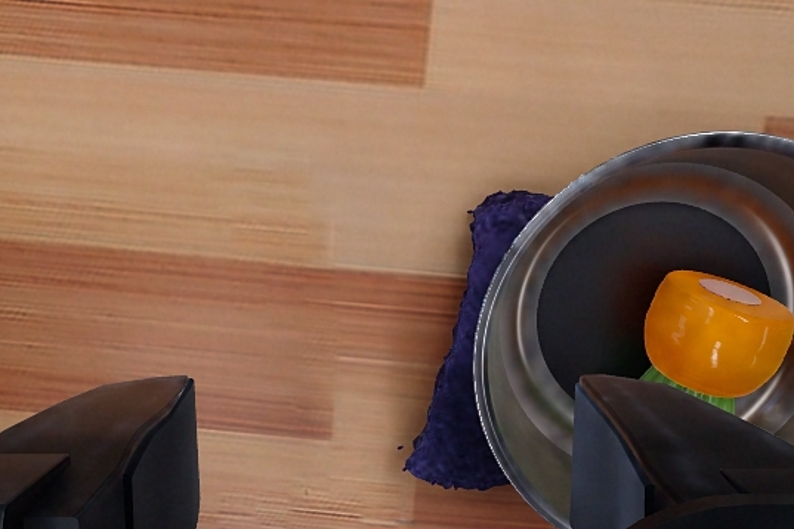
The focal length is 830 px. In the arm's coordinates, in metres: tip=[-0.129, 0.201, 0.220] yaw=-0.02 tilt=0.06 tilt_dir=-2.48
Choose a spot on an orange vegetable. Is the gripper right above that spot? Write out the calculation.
Orange vegetable: at (735, 345)
Spot straight below the gripper: (408, 271)
Gap right in the image ≈ 0.086 m
Gap up in the image ≈ -0.008 m
Image right, in the arm's axes = (cos(yaw), sin(yaw)) = (cos(-0.02), sin(-0.02)) = (1.000, -0.020)
Image up, in the arm's axes = (-sin(yaw), cos(yaw)) = (0.020, 1.000)
Move = gap right × image right + gap up × image up = 0.086 × (1.000, -0.020) + (-0.008) × (0.020, 1.000) = (0.086, -0.010) m
Goal = tip + move = (-0.129, 0.201) + (0.086, -0.010) = (-0.043, 0.191) m
Length of the move = √(0.086² + (-0.010)²) = 0.087 m
Lined up (within 0.02 m)? 0.087 ≥ 0.02, so no
